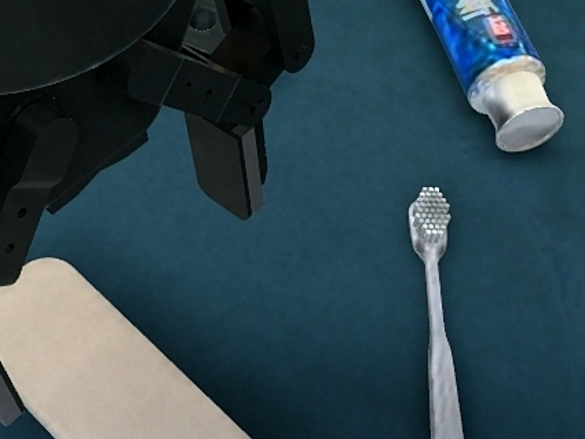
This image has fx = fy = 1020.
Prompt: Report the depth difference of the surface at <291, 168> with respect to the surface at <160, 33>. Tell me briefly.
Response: 9.5 in behind.

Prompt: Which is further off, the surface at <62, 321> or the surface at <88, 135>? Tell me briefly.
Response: The surface at <62, 321>, I'd say.

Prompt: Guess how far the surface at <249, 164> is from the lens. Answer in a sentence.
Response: I'd estimate 11.4 in.

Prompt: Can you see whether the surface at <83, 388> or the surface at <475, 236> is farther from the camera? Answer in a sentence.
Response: The surface at <475, 236> lies farther out.

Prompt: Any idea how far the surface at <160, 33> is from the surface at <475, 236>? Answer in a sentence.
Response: The distance is about 10.3 in.

